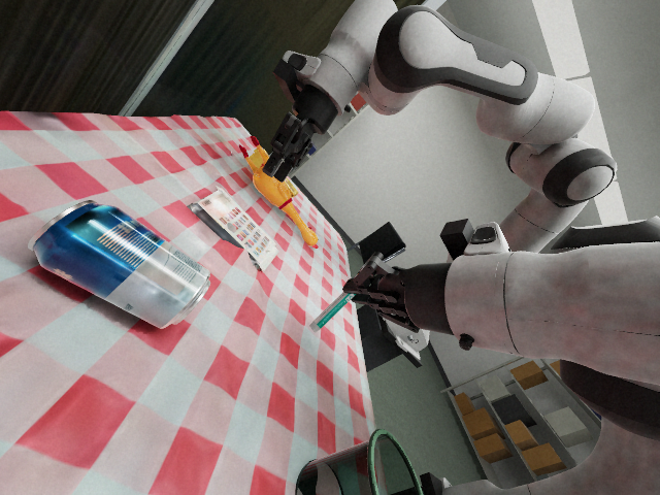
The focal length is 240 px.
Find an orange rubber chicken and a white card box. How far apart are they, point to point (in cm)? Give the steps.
Orange rubber chicken: at (285, 204), depth: about 61.2 cm
White card box: at (215, 206), depth: about 39.4 cm
Offset in the image plane: about 8.7 cm
Depth offset = 61.2 - 39.4 = 21.8 cm
Straight-line distance = sqrt(offset in the image plane^2 + depth offset^2) = sqrt(8.7^2 + 21.8^2) = 23.5 cm
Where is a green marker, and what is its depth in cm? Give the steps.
Position in the image: (343, 297)
Edge pixels: (312, 329), (347, 294)
Apparent span = sqrt((347 - 312)^2 + (329 - 294)^2) = 49 px
Actual span: about 7.4 cm
Distance = focal length * actual span / apparent span = 240 * 7.4 / 49 = 36.2 cm
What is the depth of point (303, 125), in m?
0.41
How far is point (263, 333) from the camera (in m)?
0.32
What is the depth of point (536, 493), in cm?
33.9
